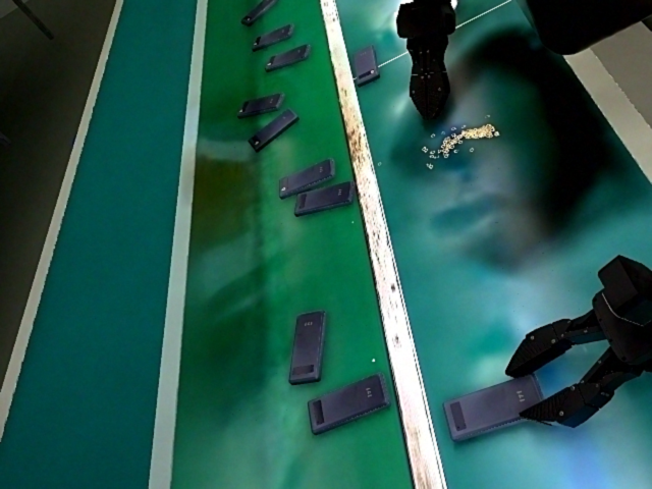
the depth at the rectangular slab at (308, 180)?
Approximately 1.091m

Farther one, the speckled edge strip at (426, 467) or the point at (290, 42)?
The point at (290, 42)

Estimate depth: the point at (28, 342).
Approximately 1.223m

how far away is the rectangular slab at (308, 180) from the speckled edge strip at (426, 467)
Approximately 0.563m

Measure how far the point at (543, 419) and the point at (68, 323) are from each other.
Approximately 0.934m

The point at (68, 323) vs the point at (97, 432), which is nearer the lens?
The point at (97, 432)

Report the depth value at the point at (147, 340).
Approximately 1.056m

From this vantage point, how far off is the point at (543, 419)?
Approximately 0.623m

